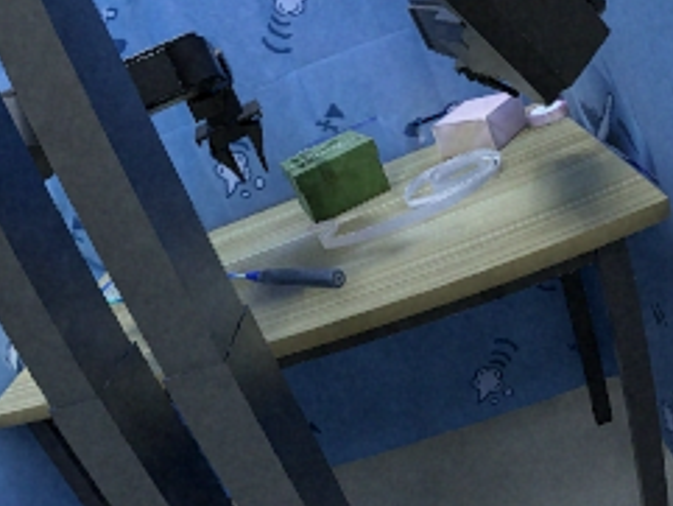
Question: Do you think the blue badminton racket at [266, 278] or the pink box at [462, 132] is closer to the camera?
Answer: The blue badminton racket.

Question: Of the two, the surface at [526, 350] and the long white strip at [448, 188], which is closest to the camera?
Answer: The long white strip at [448, 188].

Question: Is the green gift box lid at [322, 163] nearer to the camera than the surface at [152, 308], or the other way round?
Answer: The surface at [152, 308].

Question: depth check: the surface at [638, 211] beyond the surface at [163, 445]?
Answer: Yes.

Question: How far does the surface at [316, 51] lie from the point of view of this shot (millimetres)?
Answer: 1253 mm.

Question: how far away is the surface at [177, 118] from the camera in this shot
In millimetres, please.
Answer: 1325 mm.

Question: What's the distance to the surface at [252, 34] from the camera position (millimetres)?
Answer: 1246 mm.

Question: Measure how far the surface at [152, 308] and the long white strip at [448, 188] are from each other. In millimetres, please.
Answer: 720 mm.

